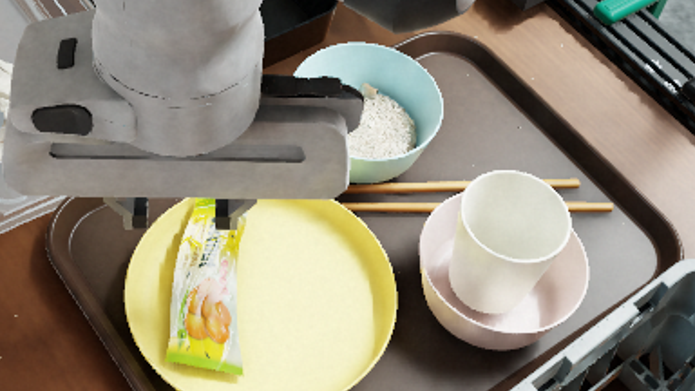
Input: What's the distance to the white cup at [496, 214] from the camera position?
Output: Approximately 742 mm.
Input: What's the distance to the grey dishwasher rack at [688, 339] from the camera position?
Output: Approximately 711 mm.
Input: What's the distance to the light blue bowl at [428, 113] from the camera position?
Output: Approximately 817 mm.
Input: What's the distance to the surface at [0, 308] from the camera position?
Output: Approximately 707 mm.
